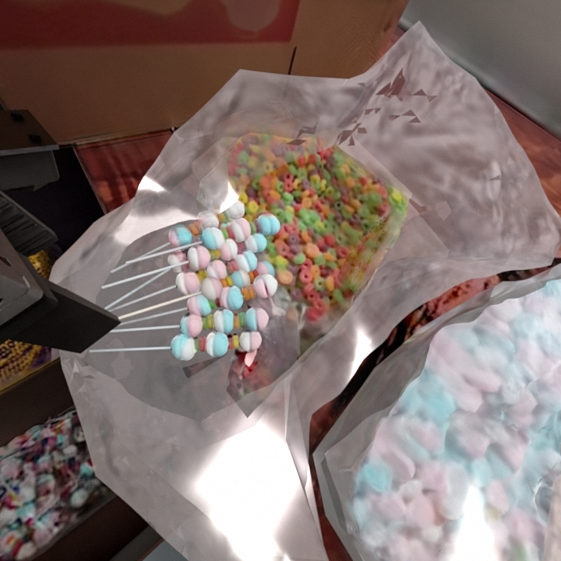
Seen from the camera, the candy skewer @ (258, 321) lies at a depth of 33.3 centimeters.
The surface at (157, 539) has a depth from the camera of 38.5 centimeters.
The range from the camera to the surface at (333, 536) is 28.5 centimeters.
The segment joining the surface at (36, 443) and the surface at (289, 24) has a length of 90.6 centimeters.
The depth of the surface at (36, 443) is 55.6 centimeters.
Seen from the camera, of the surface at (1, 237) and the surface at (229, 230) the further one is the surface at (229, 230).
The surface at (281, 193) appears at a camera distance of 43.1 centimeters.
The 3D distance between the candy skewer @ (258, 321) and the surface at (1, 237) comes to 25.5 centimeters.
